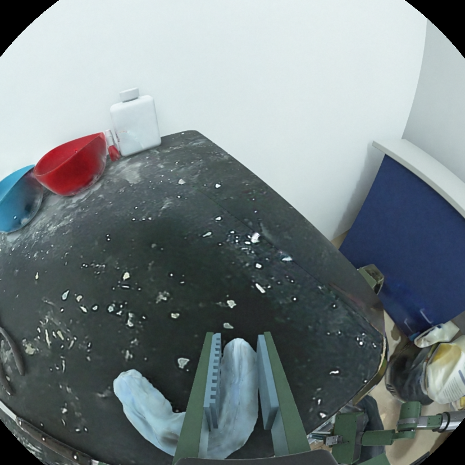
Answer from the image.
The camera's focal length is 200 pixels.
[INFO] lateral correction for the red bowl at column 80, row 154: left
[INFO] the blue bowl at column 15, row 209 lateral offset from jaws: left 30.7 cm
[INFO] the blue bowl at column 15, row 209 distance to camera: 16.5 cm
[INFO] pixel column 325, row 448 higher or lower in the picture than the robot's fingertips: lower
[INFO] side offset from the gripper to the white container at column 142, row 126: left 16.0 cm
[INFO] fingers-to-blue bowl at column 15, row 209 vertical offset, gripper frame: up 8.7 cm
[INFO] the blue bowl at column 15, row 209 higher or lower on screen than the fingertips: higher
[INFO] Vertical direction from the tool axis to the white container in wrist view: up
